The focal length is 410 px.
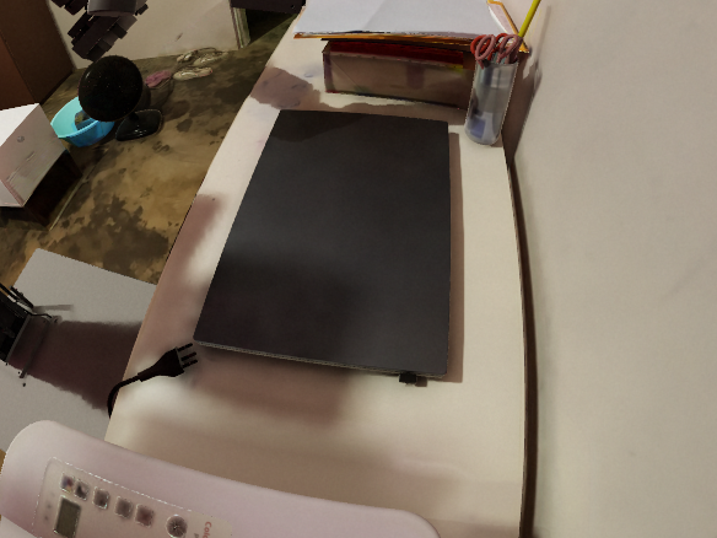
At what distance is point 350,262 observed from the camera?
0.423 m

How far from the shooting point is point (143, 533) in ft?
0.571

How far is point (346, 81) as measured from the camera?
60.2 centimetres

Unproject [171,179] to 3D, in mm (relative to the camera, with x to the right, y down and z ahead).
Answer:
(-761, -366, 1546)

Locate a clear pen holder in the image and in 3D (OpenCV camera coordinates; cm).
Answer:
[484, 106], at (16.6, -21.4, 50.1)

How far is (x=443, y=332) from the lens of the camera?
0.381m

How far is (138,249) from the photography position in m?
1.357

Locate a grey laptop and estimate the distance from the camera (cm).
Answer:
(362, 264), 42.2 cm

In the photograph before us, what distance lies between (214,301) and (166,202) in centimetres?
127.3

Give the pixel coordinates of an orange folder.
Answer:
(447,38)

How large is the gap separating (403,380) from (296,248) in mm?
175

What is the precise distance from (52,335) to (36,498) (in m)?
0.857

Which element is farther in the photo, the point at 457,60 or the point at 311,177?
the point at 457,60

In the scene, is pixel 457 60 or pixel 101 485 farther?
pixel 457 60

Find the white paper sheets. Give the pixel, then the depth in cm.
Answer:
(382, 3), 57.0 cm

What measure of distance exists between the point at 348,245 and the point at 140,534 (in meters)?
0.331

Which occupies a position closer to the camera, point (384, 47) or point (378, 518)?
point (378, 518)

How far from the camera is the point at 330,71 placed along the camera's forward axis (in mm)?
591

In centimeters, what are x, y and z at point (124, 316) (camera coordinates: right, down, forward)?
(-54.7, 10.9, 86.0)

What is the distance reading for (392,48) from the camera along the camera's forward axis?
551mm

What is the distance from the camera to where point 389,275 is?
0.415m
